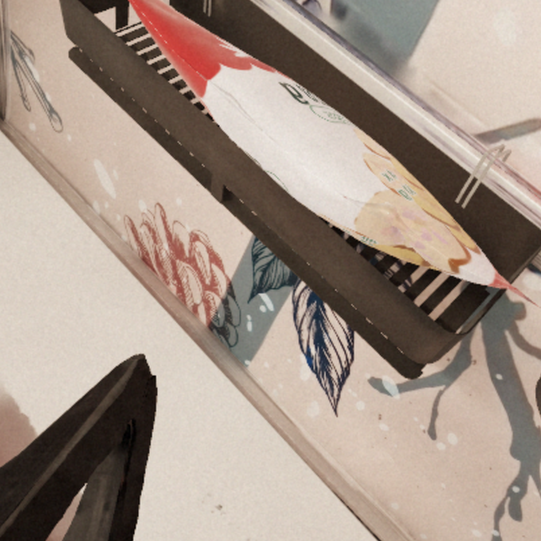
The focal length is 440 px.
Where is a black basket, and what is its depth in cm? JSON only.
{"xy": [117, 58], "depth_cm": 31.6}
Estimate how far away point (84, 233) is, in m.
0.651
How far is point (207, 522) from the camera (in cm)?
46.9
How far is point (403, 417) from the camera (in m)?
0.520
